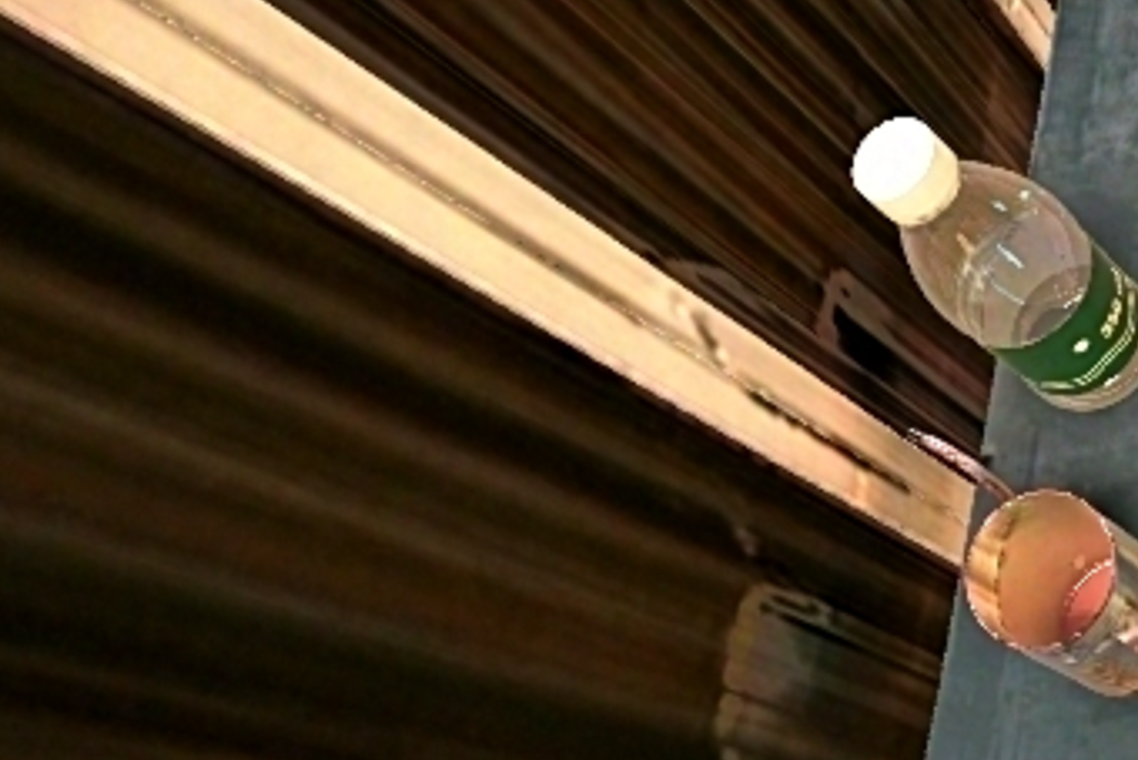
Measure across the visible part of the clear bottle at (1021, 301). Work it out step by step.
Real size ≈ 5.7 cm
Edge pixels: (979, 344), (1087, 236)
Size in pixels = √((1087 − 979)² + (344 − 236)²) = 153 px
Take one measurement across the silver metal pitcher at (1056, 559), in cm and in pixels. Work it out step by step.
Real size ≈ 5.8 cm
Edge pixels: (1012, 645), (1087, 502)
Size in pixels = √((1087 − 1012)² + (645 − 502)²) = 161 px
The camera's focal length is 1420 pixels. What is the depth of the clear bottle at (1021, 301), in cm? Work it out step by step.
Distance from the camera = focal length × real size ÷ size in pixels = 1420 × 5.7 ÷ 153 = 52.9 cm
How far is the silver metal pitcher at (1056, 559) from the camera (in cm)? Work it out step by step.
Distance from the camera = focal length × real size ÷ size in pixels = 1420 × 5.8 ÷ 161 = 51.2 cm
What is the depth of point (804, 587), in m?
0.660
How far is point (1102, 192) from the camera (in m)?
0.633
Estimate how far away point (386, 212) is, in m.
0.471
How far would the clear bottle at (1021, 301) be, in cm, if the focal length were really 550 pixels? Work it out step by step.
Distance from the camera = focal length × real size ÷ size in pixels = 550 × 5.7 ÷ 153 = 20.5 cm
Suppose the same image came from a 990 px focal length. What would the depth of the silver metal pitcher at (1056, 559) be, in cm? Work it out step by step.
Distance from the camera = focal length × real size ÷ size in pixels = 990 × 5.8 ÷ 161 = 35.7 cm
